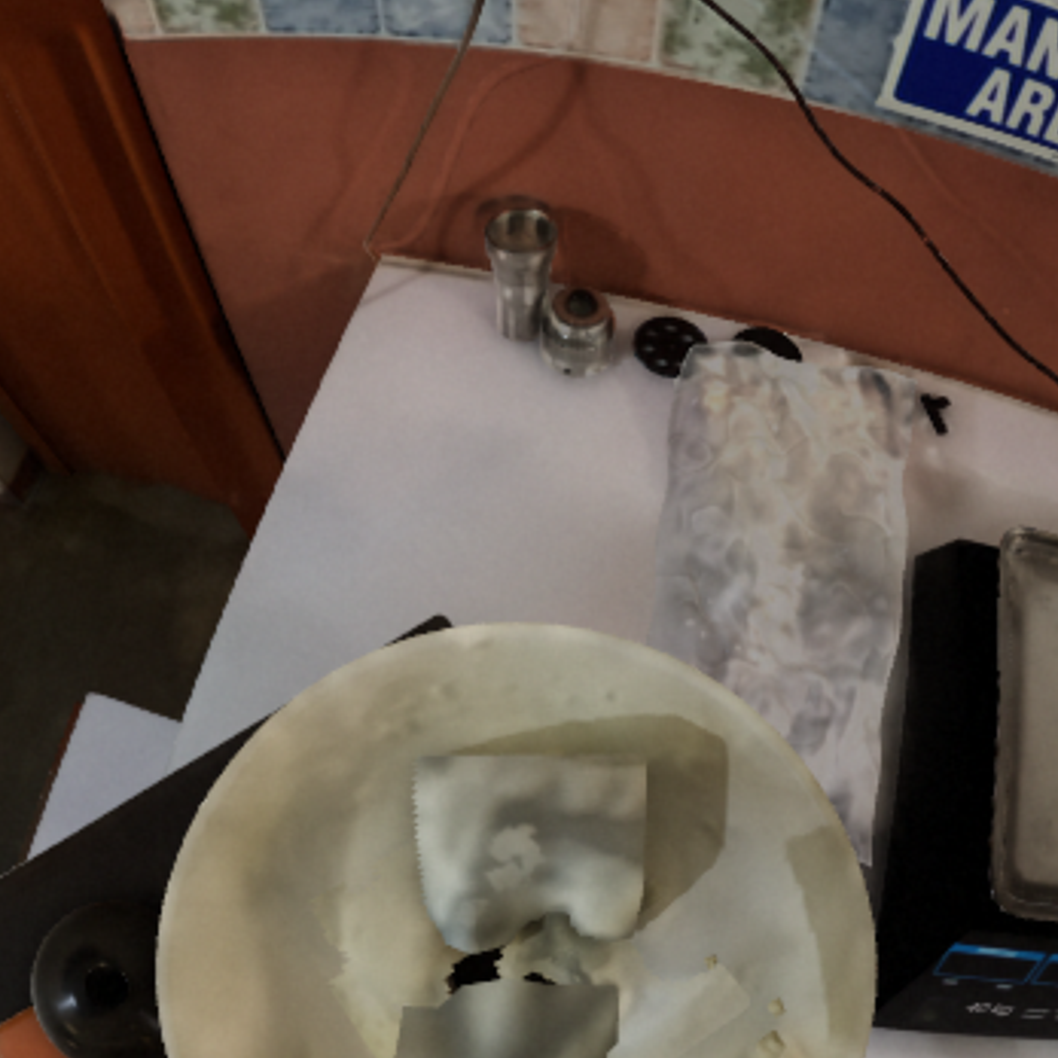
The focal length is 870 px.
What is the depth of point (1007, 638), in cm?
45.1
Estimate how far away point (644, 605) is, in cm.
59.8
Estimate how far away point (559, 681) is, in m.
0.27
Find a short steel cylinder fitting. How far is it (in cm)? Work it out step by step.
Pixel: (565, 321)
Endpoints: (577, 287), (577, 378)
Size in pixels = 378 - 287 = 91 px
Real size ≈ 7.2 cm
Distance from the camera = focal length · real size / size in pixels = 870 · 7.2 / 91 = 68.8 cm
